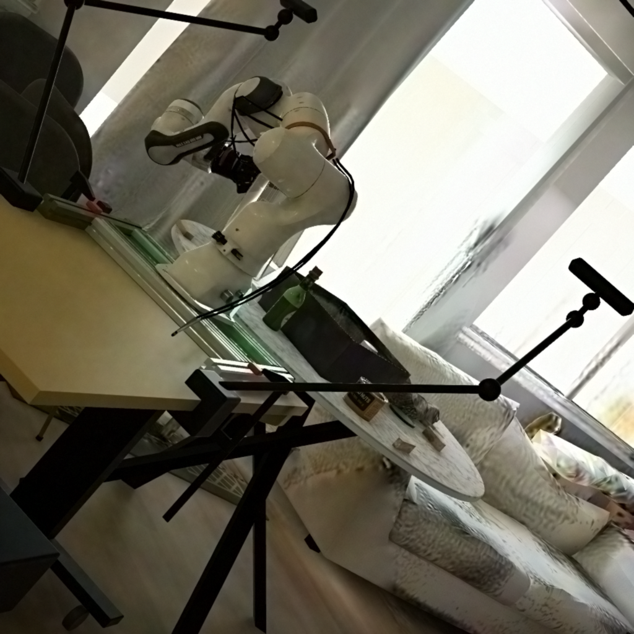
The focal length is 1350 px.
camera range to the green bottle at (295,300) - 10 feet
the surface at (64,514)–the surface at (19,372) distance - 4 feet
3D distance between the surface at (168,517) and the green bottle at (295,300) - 2 feet
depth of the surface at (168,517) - 9 feet
